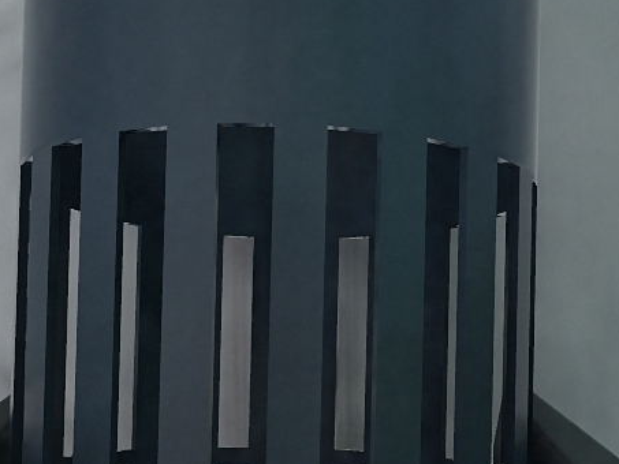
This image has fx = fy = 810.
So how far away from us is the spot at pixel x=474, y=97 in this picture? -> 9 centimeters
From the camera, how far is the dark slotted pot at x=305, y=150? -> 8 centimeters
At what distance from the camera does the spot at pixel x=60, y=135 appear? -> 9 centimeters
Answer this for the image: the spot at pixel x=182, y=265 closer to the camera than the spot at pixel x=595, y=313? (yes/no) -> yes
Depth of the spot at pixel x=323, y=242 from the viewer? -> 8 centimeters
